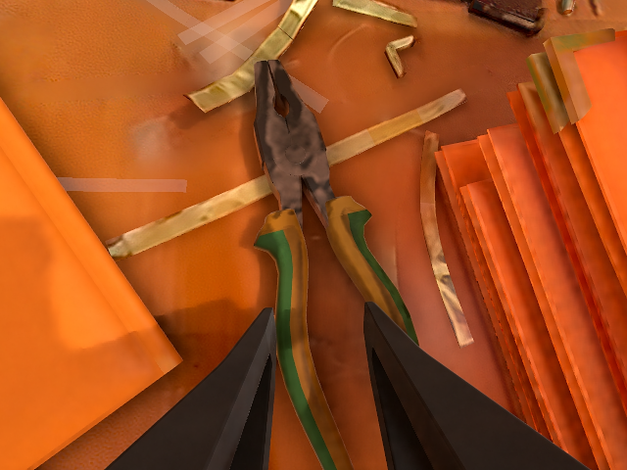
[request] So how much further back is the pale yellow strip at (382, 12) than pixel (247, 189), then? Use cm. Answer in JSON.
[reply] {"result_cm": 3.0}
[request] need distance the green handled pliers at (292, 145) to the long yellowish strip at (135, 244)
Use cm. Answer in JSON.
[reply] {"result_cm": 7.4}
[request] How far does the narrow beige strip at (458, 322) lie from the point of view of this shot? Use cm. Answer in JSON.
[reply] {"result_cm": 14.3}
[request] The green handled pliers at (292, 145) — depth? Use cm. Answer in JSON.
[reply] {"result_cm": 13.2}
